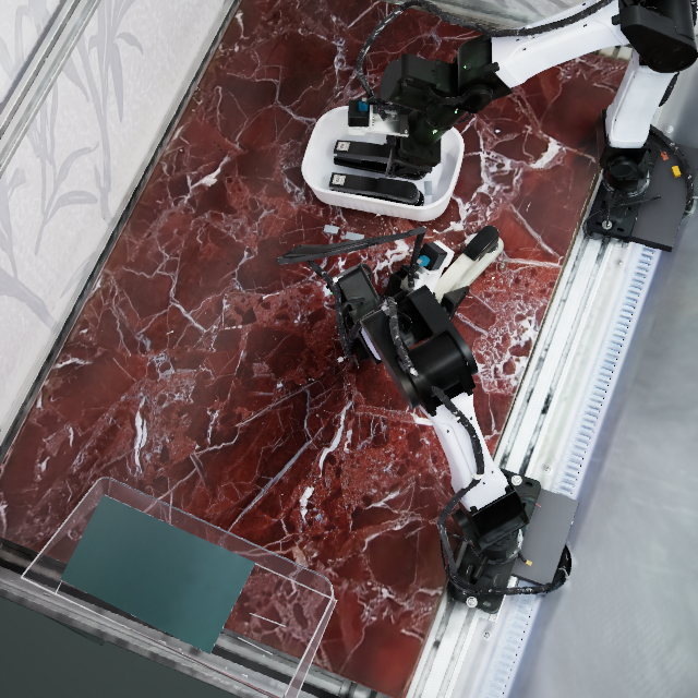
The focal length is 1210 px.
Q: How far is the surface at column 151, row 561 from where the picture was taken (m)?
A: 1.42m.
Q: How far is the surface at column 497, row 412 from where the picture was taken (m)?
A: 1.79m.
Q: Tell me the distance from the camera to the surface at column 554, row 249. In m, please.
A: 1.89m.
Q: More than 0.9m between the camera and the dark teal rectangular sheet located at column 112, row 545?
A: Yes.
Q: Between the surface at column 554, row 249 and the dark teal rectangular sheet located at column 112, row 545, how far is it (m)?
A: 0.85m.
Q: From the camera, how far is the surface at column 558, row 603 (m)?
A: 1.67m.
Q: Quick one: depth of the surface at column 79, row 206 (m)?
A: 1.93m.
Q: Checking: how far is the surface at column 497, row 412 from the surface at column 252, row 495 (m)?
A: 0.38m.
